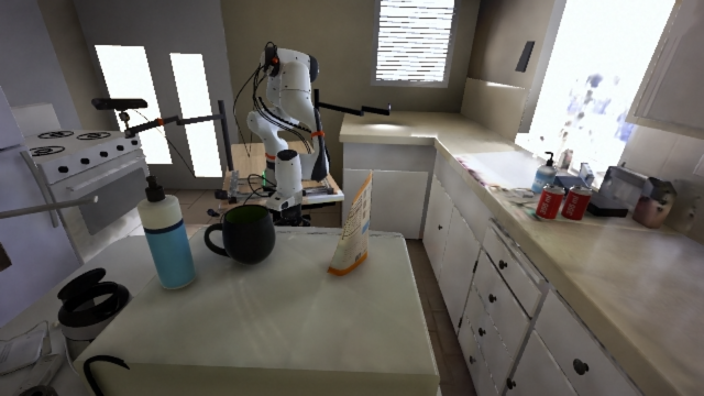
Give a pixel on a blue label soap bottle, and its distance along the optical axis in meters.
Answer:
(171, 244), 0.516 meters

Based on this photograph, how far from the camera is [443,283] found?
6.309 feet

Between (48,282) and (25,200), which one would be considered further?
(48,282)

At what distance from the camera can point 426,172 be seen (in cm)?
231.8

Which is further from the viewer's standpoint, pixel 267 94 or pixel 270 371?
pixel 267 94

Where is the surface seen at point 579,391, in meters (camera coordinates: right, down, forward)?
(0.592, 0.503, 0.770)

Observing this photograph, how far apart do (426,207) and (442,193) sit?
44.9 cm

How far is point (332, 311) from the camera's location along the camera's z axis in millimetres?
518

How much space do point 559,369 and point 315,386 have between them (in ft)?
2.636

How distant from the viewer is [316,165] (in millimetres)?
1037

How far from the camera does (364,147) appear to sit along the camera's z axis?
224.9 centimetres

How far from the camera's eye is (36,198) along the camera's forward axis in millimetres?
1472

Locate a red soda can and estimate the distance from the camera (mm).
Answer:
(576, 210), 1048 mm

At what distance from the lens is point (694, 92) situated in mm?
722

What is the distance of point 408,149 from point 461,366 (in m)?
1.446

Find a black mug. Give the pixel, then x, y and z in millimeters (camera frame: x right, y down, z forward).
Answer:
[243, 229], at (-209, 60, 568)

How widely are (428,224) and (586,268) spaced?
1555 millimetres

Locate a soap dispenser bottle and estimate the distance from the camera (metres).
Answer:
(542, 173), 1.245 metres

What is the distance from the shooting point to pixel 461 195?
1696mm

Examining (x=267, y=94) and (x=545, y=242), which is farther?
(x=267, y=94)

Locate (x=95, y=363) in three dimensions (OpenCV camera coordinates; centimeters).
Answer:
(-37.1, 23.9, 42.6)
